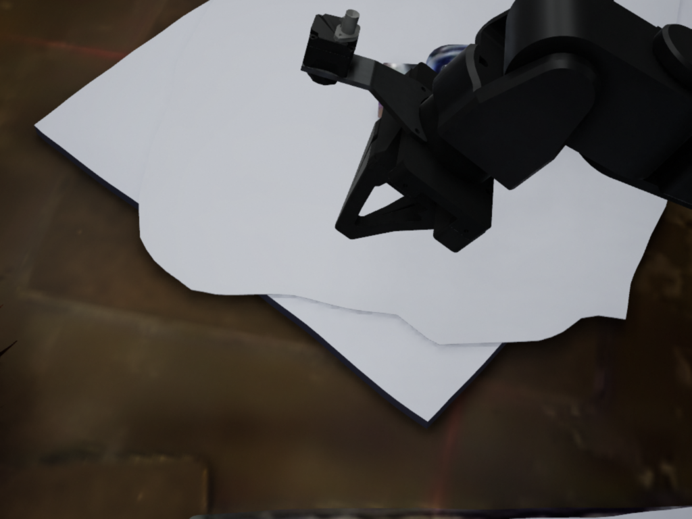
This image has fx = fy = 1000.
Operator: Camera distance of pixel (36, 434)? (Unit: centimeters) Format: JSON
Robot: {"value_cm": 72.4}
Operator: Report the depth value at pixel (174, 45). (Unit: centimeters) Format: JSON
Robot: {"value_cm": 96.5}
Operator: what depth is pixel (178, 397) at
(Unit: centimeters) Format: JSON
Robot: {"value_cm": 74.3}
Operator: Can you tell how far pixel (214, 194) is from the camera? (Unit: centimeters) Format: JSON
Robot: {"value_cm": 84.6}
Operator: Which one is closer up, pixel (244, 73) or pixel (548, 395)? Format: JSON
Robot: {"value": "pixel (548, 395)"}
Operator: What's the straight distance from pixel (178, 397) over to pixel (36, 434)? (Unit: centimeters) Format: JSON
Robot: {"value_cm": 10.4}
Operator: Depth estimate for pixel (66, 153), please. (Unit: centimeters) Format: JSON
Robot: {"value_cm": 88.3}
